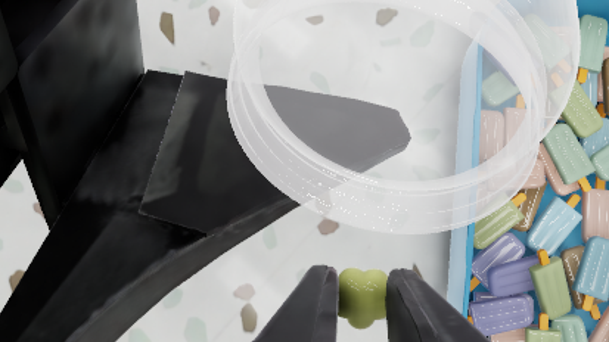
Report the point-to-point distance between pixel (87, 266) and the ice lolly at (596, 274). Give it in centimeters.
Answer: Approximately 22.2 centimetres.
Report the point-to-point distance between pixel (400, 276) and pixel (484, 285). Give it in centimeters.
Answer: Approximately 17.6 centimetres.
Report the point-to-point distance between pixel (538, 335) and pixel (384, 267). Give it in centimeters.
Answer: Approximately 7.6 centimetres.
